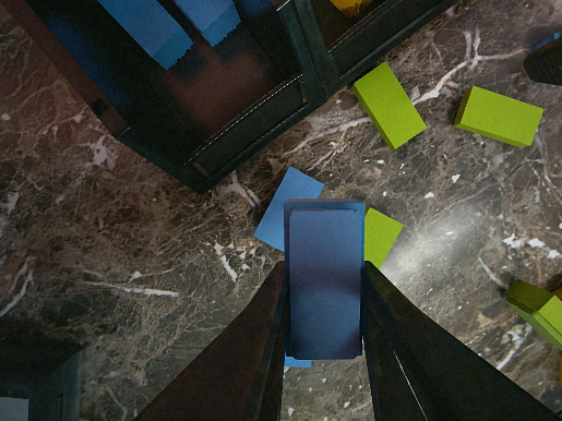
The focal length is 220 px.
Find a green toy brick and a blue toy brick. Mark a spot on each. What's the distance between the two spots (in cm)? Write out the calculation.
Green toy brick: pixel (384, 108), depth ≈ 18.2 cm
Blue toy brick: pixel (151, 33), depth ≈ 16.3 cm
Difference across the image ≈ 18.3 cm
Depth difference = 18.2 − 16.3 = 1.9 cm
Distance = √(difference across the image² + depth difference²) = √(18.3² + 1.9²) = 18.4 cm
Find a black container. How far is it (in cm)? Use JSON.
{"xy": [375, 32], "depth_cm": 15.4}
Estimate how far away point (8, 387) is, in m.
0.168
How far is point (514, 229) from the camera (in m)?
0.208
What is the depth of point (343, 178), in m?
0.201
